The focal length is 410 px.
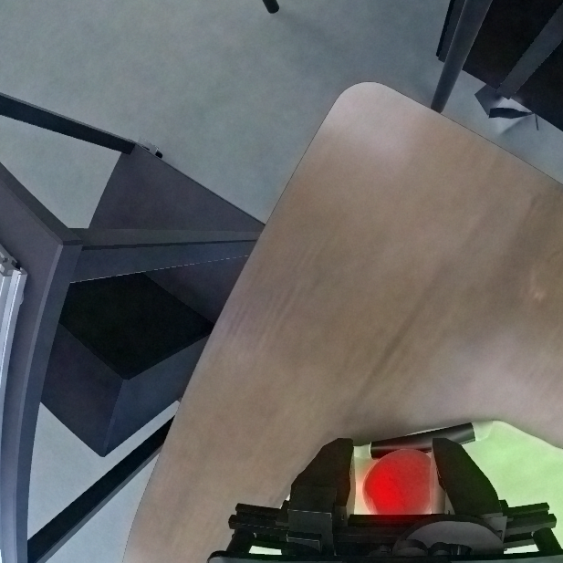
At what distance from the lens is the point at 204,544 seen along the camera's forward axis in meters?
0.239

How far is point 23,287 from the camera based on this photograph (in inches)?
8.62

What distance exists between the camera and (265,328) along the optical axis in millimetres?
206

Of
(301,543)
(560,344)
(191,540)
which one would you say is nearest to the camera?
(301,543)

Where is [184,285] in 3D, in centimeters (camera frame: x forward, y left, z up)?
(85.4, 20.7, -1.0)

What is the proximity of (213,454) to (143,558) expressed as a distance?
140 millimetres

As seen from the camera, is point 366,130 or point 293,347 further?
point 293,347

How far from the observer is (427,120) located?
0.569 ft

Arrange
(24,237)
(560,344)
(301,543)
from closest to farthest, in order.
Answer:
(301,543) < (560,344) < (24,237)

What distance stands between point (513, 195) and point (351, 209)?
7.9 centimetres

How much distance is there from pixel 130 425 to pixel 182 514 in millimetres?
431

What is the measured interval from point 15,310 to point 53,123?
21.13 inches

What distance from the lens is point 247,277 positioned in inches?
8.08

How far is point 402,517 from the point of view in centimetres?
10.6

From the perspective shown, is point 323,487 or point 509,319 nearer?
point 323,487

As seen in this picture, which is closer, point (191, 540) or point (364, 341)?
point (364, 341)

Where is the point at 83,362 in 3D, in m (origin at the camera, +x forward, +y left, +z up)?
(0.544, 0.292, -0.120)

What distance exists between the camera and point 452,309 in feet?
0.593

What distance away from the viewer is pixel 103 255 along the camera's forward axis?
276 mm

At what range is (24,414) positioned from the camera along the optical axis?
24.5 centimetres

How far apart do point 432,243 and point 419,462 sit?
0.341ft

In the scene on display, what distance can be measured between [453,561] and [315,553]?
0.124 feet

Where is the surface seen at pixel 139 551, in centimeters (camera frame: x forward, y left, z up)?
(25.8, 12.3, -20.5)
